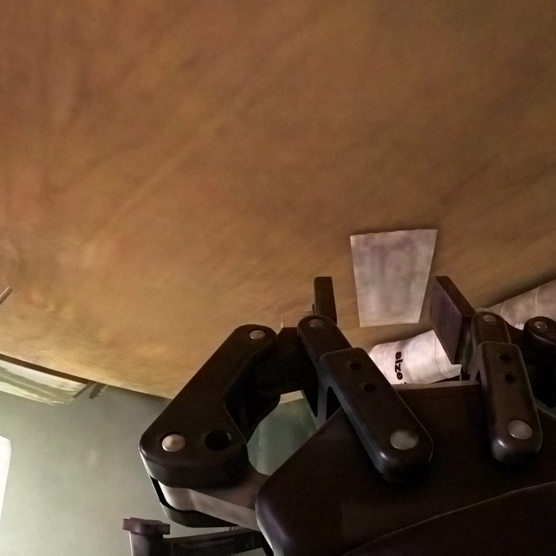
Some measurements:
Q1. Find the depth of the bandage strip at (393, 257).
A1. 16.8 centimetres

Q2. which of pixel (491, 260) and pixel (330, 36) does the camera see from farther away
A2. pixel (491, 260)

Q3. Estimate the camera's range to pixel (358, 437).
A3. 8.1 centimetres

Q4. Estimate depth: pixel (206, 478).
A4. 7.5 centimetres

Q5. Checking: how far is pixel (283, 204) from my camera right now?
A5. 14.3 centimetres

